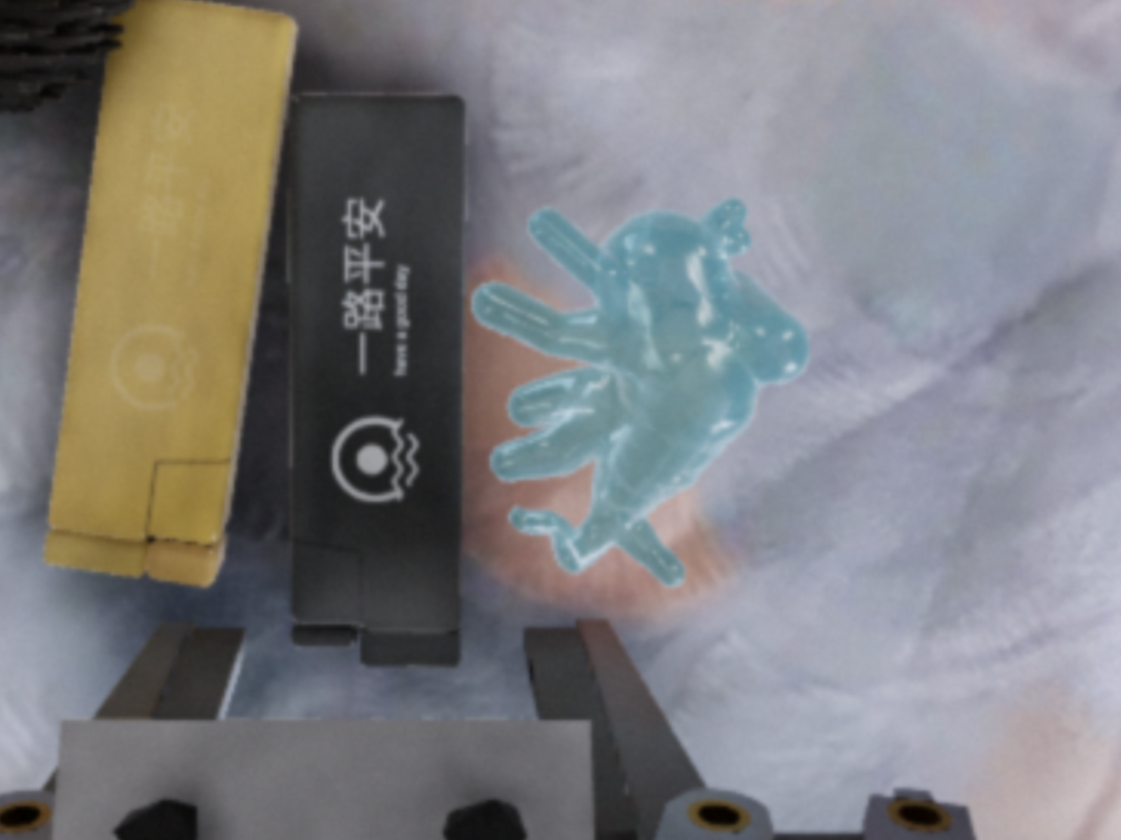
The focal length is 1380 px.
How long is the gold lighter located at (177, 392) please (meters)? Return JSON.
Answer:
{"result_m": 0.079}
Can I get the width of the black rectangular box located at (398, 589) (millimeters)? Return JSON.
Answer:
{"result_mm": 24}
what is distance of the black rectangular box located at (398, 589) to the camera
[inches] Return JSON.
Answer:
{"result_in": 7.6}
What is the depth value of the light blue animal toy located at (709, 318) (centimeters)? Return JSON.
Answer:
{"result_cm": 17.5}
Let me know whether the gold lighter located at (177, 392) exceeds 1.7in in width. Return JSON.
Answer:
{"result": false}
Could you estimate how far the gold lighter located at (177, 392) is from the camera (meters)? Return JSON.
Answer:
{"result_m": 0.189}
